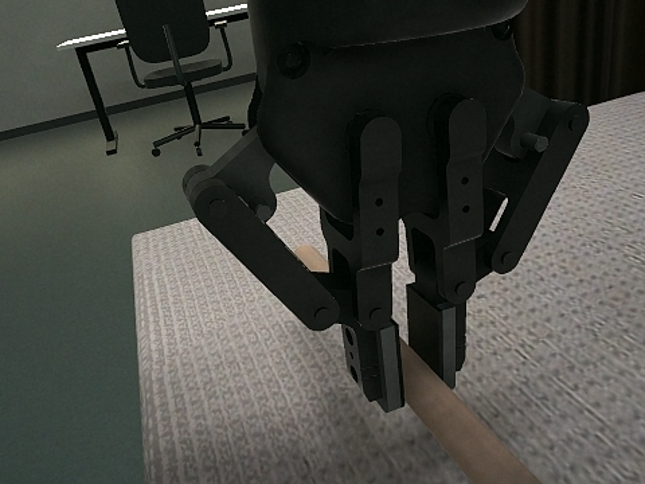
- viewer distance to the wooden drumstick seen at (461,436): 16 centimeters
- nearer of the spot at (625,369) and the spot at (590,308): the spot at (625,369)
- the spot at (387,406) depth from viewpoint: 19 centimeters
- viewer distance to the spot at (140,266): 42 centimeters
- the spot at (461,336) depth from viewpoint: 20 centimeters
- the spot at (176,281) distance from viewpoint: 39 centimeters
